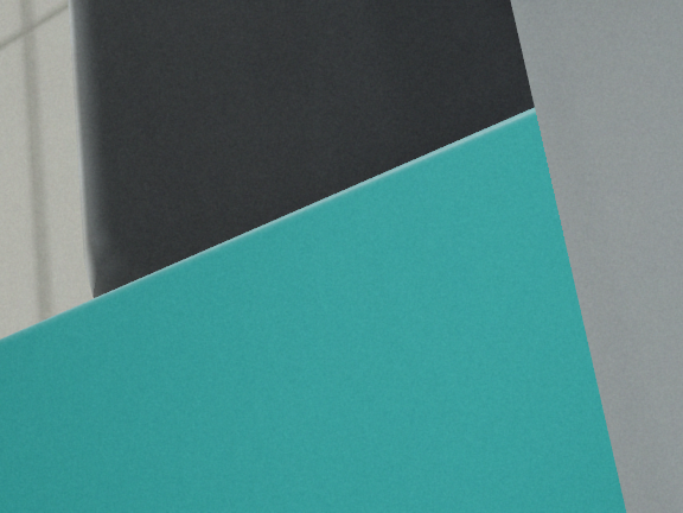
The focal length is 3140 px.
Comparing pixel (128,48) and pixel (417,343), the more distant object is pixel (128,48).
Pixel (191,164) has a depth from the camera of 91.0 cm.
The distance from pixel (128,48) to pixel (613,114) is 73.0 cm.
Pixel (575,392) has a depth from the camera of 60.0 cm.
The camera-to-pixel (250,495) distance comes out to 63.4 cm.
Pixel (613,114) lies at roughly 25.3 cm from the camera.
